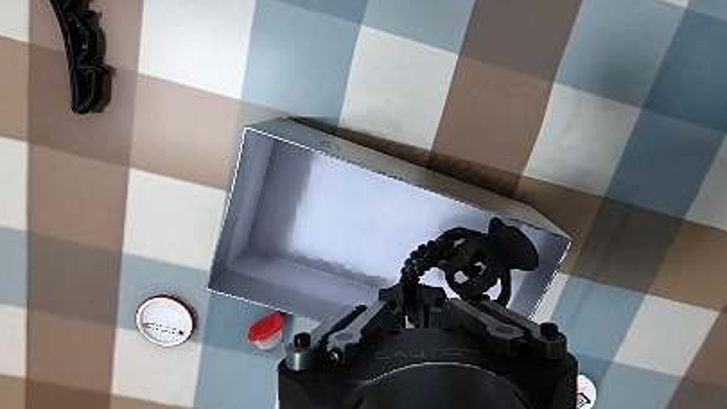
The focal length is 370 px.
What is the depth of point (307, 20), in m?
0.23
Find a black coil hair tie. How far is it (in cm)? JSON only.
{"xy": [429, 246], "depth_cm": 22.2}
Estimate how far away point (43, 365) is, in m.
0.29
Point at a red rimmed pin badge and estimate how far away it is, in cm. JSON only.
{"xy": [158, 325], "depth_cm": 28.3}
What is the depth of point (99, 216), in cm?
26.3
